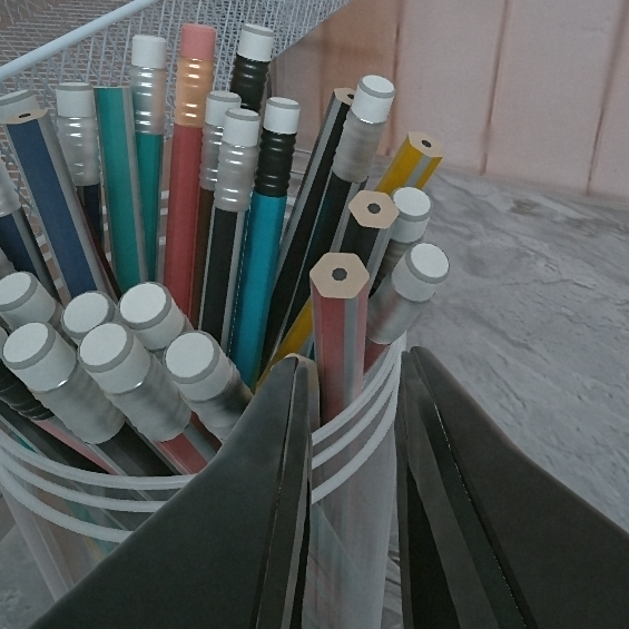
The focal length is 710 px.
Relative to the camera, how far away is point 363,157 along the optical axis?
5.31 inches

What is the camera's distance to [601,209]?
425 mm

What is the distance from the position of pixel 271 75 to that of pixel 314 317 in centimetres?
44.1

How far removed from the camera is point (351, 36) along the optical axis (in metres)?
0.474

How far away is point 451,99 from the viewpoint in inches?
18.68

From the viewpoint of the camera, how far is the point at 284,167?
0.490 feet

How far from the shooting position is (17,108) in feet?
0.407

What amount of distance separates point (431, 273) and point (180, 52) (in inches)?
3.03

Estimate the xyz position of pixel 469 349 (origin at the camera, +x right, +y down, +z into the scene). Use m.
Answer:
(0.073, 0.016, 0.336)

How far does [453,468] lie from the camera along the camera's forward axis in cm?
6.6

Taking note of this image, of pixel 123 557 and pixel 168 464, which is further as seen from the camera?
pixel 168 464

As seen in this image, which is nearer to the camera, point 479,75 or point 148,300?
point 148,300

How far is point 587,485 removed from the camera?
28.0 centimetres

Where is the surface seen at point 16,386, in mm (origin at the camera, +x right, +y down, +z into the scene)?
(-39, 10, 95)

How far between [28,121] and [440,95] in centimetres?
40.3

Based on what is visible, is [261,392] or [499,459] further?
[261,392]

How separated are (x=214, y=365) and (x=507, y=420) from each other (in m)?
0.241
